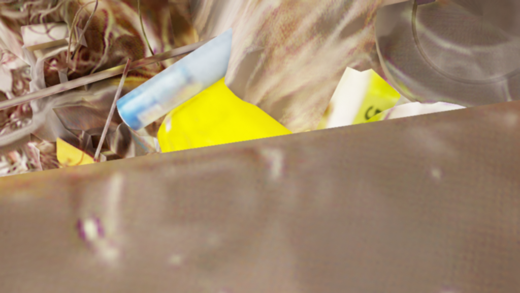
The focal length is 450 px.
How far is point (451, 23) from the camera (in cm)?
35.0
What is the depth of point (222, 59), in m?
0.467
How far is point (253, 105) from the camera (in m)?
0.484
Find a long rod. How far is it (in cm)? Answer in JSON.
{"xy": [60, 88], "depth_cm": 50.2}
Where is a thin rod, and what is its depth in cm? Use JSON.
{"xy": [114, 106], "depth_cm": 50.6}
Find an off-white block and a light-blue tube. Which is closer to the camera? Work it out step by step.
Off-white block: at (35, 42), depth ≈ 54.2 cm
Light-blue tube: at (192, 67), depth ≈ 46.8 cm
Depths: 46.8 < 54.2
Closer to the camera: light-blue tube
